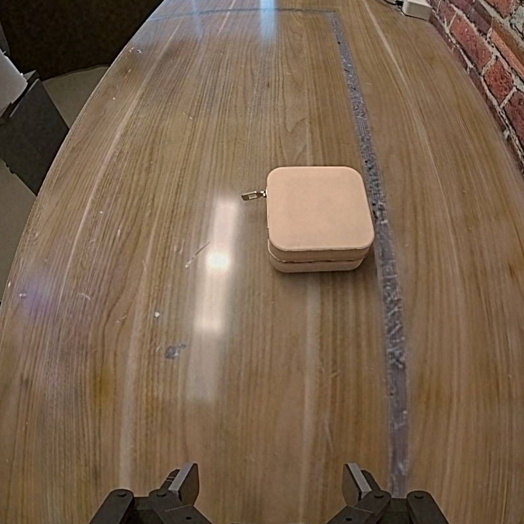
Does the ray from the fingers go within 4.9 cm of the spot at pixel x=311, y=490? nope
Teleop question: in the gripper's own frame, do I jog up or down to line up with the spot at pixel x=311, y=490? down
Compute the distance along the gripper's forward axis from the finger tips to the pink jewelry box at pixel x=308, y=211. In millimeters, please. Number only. 101
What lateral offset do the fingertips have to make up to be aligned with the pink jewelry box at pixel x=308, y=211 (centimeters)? right by 3.3
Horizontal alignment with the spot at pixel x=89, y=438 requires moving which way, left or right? left
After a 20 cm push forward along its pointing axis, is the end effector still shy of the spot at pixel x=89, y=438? nope
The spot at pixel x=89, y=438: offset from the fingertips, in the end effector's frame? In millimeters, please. left by 186, then down by 32, then forward by 97
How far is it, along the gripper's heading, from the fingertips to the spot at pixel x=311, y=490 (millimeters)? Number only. 87
